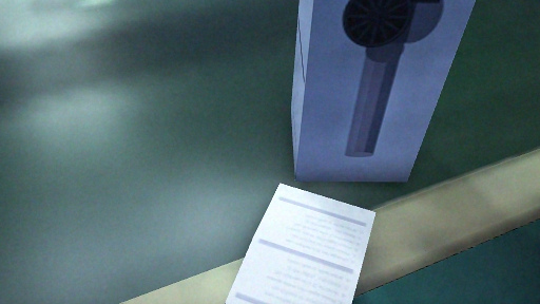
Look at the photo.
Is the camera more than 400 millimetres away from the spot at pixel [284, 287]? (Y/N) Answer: N
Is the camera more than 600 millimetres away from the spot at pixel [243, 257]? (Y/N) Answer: N
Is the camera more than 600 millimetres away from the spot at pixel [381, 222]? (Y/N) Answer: N
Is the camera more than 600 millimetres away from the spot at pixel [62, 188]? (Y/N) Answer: N
